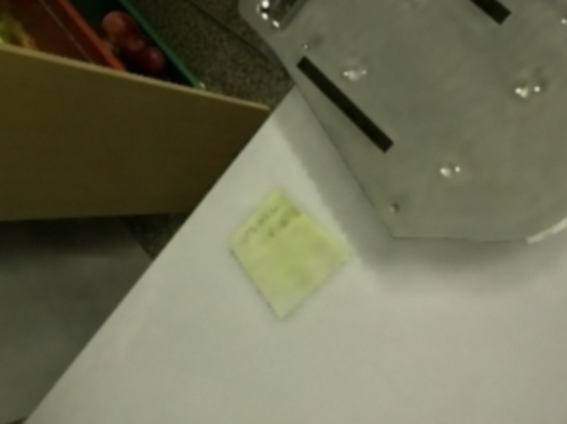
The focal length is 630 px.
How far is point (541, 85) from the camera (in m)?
0.387
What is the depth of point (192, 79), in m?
1.151
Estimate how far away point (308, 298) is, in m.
0.481
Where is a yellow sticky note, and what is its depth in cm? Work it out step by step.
Position in the image: (281, 239)
Opposite edges: (248, 219), (316, 287)
Size in pixels = √((316 − 248)² + (287 − 219)²) = 96 px
Physical size ≈ 7.7 cm
Depth = focal length × physical size / size in pixels = 630 × 7.7 / 96 = 50.5 cm
